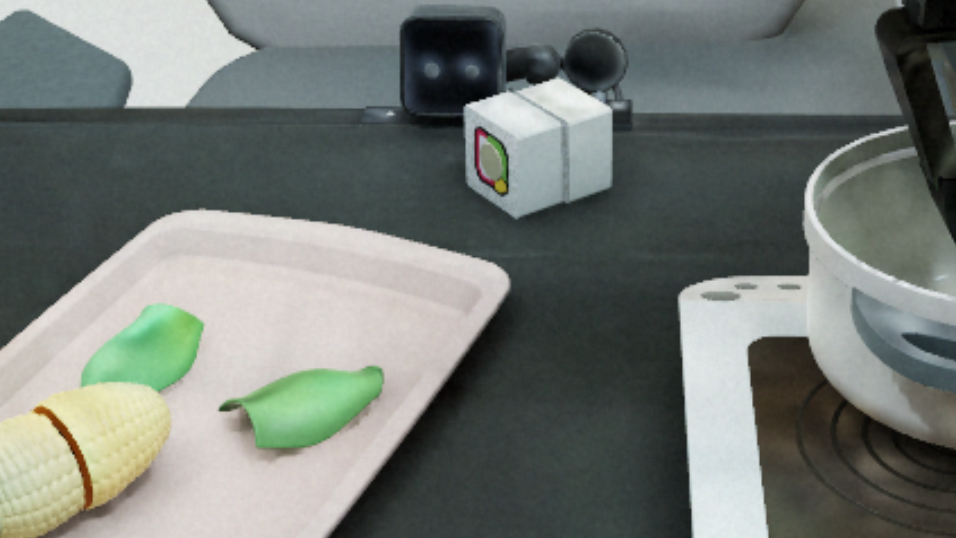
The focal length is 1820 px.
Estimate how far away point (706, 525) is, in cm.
50.3
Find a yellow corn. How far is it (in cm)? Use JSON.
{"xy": [7, 487], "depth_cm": 53.6}
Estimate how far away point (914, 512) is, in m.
0.505
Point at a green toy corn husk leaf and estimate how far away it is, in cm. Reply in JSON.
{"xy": [274, 405], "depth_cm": 59.2}
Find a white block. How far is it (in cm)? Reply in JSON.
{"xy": [586, 141], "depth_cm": 72.0}
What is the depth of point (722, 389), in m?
0.559
